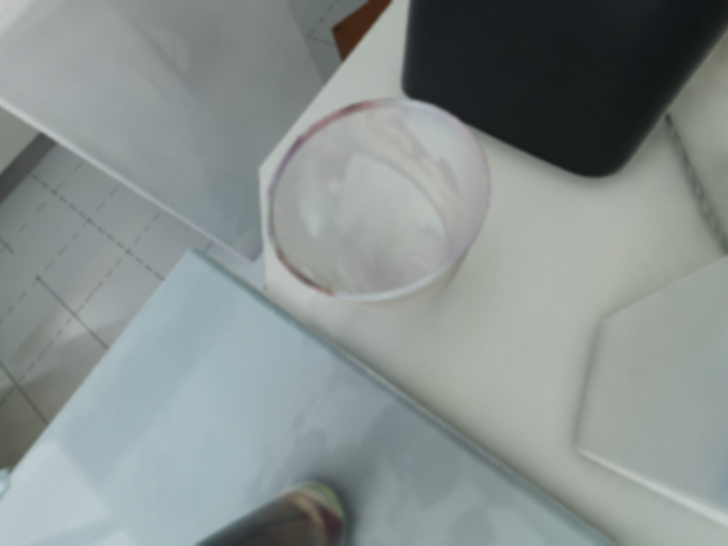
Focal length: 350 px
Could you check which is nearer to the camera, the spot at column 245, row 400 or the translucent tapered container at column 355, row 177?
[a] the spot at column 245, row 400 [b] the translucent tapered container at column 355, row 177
[b] the translucent tapered container at column 355, row 177
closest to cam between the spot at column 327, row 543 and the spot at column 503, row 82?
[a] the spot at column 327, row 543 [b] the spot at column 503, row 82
[a] the spot at column 327, row 543
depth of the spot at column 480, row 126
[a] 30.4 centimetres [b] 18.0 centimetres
[a] 30.4 centimetres
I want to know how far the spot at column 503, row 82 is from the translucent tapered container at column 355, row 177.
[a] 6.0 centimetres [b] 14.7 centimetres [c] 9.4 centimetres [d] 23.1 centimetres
[b] 14.7 centimetres
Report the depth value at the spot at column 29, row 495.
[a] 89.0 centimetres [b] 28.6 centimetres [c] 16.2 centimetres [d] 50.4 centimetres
[b] 28.6 centimetres
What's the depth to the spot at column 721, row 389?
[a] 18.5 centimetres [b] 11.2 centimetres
[b] 11.2 centimetres
